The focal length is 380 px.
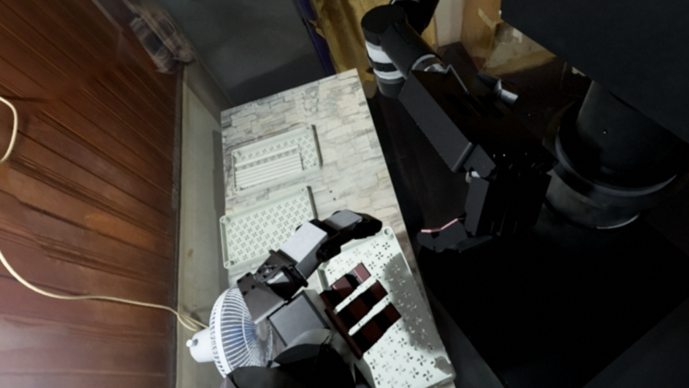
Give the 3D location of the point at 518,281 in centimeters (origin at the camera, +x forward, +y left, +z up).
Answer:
(93.6, -43.4, -21.8)

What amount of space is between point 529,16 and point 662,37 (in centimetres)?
13.0

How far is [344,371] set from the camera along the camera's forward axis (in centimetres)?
20.8

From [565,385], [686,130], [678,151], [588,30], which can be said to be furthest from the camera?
[565,385]

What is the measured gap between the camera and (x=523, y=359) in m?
0.976

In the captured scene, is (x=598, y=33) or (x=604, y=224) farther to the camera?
(x=604, y=224)

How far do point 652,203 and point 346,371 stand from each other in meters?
0.445

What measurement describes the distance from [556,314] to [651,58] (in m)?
0.903

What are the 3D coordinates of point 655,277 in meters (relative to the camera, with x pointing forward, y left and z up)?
(0.967, -0.828, -0.222)

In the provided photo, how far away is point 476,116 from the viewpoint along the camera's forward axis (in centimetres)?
39.4

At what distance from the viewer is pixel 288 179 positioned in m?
1.135

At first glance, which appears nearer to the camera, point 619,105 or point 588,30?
point 588,30

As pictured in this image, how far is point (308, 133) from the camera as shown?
1.193m

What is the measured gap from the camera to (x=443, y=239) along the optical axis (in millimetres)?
408

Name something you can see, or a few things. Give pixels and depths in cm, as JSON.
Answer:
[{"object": "white perforated shelf tray", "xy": [268, 204], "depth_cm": 112.0}]

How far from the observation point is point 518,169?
357mm

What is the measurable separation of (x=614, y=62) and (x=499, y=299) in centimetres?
87.5

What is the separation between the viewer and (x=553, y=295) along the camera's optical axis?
35.71 inches
